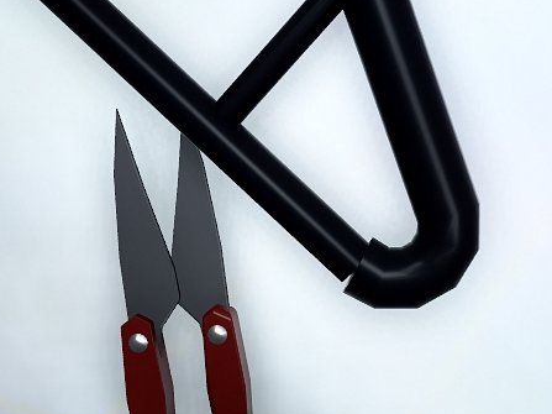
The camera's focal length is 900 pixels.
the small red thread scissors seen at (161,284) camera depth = 19.2 cm
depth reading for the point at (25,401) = 20.5 cm
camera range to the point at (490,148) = 19.9 cm
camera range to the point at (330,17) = 17.5 cm
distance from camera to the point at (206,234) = 19.2 cm
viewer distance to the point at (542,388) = 20.6 cm
